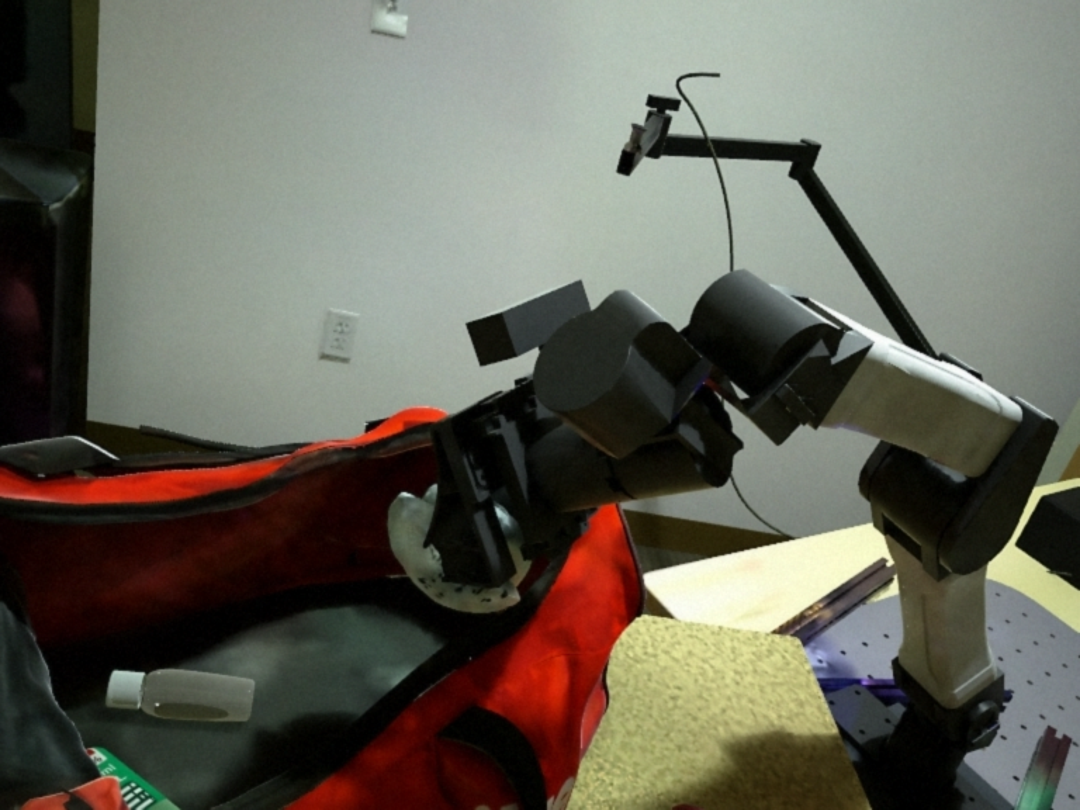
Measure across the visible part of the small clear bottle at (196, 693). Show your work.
Physical size ≈ 3.3 cm
Edge pixels: (194, 719), (198, 672)
Apparent size = √((198 − 194)² + (719 − 672)²) = 47 px
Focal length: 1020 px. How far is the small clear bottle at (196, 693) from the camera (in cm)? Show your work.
Depth = focal length × physical size ÷ apparent size = 1020 × 3.3 ÷ 47 = 71.6 cm
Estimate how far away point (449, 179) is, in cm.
213.4
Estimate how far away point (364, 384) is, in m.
2.351
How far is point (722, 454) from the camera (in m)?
0.545
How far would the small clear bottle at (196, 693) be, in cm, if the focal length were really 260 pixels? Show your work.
Depth = focal length × physical size ÷ apparent size = 260 × 3.3 ÷ 47 = 18.3 cm
